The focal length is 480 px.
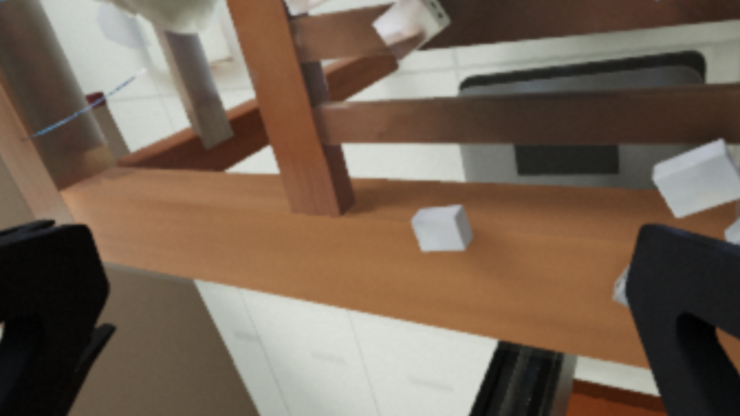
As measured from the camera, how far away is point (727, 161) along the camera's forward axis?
20.5 centimetres

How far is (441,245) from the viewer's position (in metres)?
0.31

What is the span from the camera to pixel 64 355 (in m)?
0.08

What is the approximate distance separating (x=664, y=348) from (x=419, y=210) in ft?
0.84

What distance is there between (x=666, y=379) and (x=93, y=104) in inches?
19.73

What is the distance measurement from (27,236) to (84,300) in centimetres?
1.5

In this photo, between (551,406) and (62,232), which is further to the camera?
(551,406)

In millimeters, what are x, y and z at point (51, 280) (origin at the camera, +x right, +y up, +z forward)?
(-45, -10, 73)

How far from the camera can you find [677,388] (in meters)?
0.07

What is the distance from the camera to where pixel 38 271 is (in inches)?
2.77

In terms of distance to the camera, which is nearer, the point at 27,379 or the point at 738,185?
the point at 27,379

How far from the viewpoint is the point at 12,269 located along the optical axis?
2.59 inches

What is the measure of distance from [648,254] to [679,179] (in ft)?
0.60

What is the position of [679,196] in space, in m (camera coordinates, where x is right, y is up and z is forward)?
(0.151, 0.006, 0.223)

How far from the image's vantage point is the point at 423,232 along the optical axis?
0.31 metres

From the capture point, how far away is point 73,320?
78 millimetres

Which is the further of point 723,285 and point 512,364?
point 512,364

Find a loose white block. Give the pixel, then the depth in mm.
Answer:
(401, 25), 251 mm
